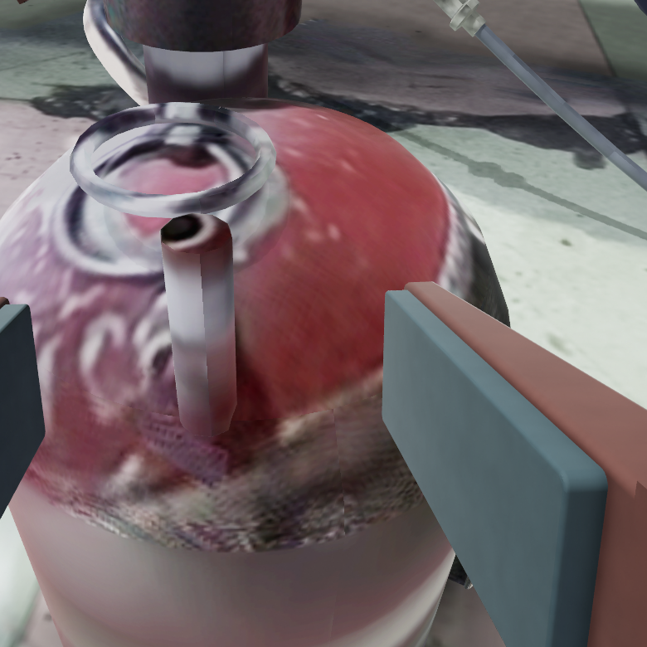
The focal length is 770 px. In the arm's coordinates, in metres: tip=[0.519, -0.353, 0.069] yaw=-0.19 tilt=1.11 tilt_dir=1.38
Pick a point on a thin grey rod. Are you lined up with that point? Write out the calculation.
Thin grey rod: pixel (471, 18)
Spot straight below the gripper: (219, 470)
Gap right in the image ≈ 0.133 m
Gap up in the image ≈ 0.322 m
Image right, in the arm's axes = (cos(yaw), sin(yaw)) = (cos(-0.19), sin(-0.19)) = (0.982, -0.189)
Image up, in the arm's axes = (-sin(yaw), cos(yaw)) = (0.189, 0.982)
Move = gap right × image right + gap up × image up = 0.133 × (0.982, -0.189) + 0.322 × (0.189, 0.982) = (0.191, 0.291) m
Goal = tip + move = (0.519, -0.353) + (0.191, 0.291) = (0.710, -0.062) m
Distance to move = √(0.191² + 0.291²) = 0.348 m
Lined up (within 0.02 m)? 0.348 ≥ 0.02, so no
